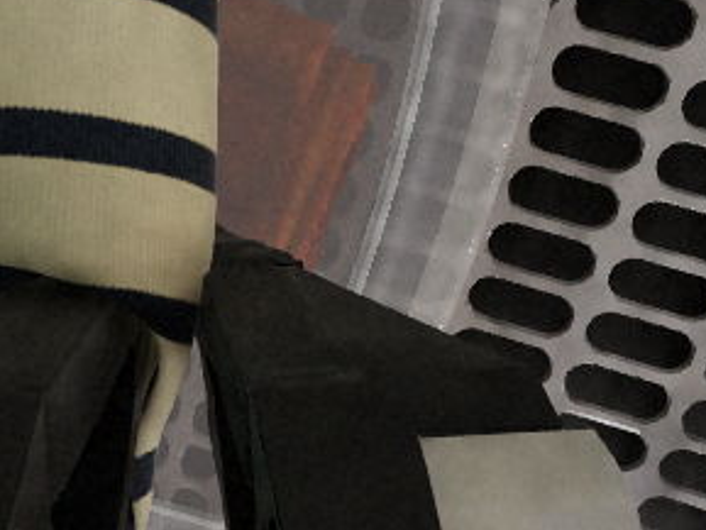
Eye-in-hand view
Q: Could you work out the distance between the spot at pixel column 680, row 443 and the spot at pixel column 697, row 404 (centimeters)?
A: 1.3 centimeters
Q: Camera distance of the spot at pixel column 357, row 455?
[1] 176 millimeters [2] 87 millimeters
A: 2
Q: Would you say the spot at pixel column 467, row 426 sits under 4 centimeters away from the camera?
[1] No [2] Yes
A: 1
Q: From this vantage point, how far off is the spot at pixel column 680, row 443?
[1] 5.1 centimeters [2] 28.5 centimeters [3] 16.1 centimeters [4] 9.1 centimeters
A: 2
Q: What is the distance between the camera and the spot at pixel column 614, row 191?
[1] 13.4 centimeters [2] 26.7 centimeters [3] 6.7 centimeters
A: 2
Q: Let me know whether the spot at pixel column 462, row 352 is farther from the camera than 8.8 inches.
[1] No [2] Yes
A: 1
